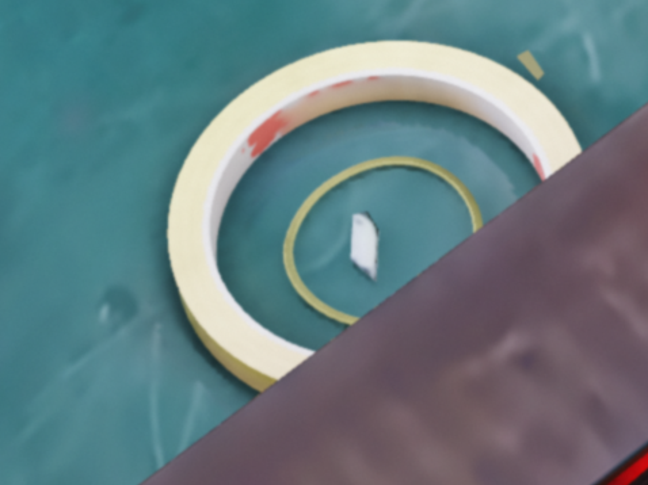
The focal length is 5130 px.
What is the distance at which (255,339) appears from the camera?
1.128 metres

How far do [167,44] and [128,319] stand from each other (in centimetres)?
7.6

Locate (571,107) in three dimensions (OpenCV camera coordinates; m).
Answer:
(0.056, -0.031, 1.164)

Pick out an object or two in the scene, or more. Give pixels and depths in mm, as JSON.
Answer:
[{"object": "yellow rubber band", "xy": [397, 159], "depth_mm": 1160}, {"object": "yellow tape roll", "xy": [289, 94], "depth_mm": 1163}]

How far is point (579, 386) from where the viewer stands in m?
1.021

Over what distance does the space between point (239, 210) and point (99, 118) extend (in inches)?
1.71

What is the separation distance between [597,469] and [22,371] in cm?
18.2

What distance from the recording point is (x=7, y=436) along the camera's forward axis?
1.135 meters

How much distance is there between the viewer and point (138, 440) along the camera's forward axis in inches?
44.48

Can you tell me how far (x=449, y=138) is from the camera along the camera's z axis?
116.4 centimetres

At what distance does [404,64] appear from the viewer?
116.4 centimetres

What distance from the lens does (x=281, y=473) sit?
101.9 cm

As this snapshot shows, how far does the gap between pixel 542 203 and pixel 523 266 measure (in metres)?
0.015

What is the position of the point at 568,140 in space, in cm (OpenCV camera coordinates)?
(5.5, -2.3, 114.6)

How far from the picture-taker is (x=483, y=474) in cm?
101.2

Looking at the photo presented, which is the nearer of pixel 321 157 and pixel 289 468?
pixel 289 468
